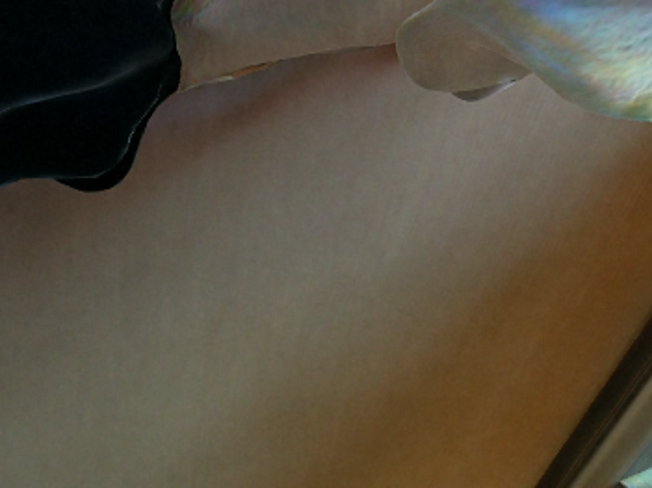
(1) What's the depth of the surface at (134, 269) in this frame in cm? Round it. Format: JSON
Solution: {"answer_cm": 51}
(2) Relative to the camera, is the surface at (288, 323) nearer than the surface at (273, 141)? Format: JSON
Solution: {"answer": false}
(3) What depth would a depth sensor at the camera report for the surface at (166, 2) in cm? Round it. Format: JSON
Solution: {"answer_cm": 35}
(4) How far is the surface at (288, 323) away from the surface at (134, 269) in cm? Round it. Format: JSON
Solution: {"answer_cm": 13}
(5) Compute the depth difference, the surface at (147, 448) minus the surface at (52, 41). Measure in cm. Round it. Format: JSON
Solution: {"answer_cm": 41}
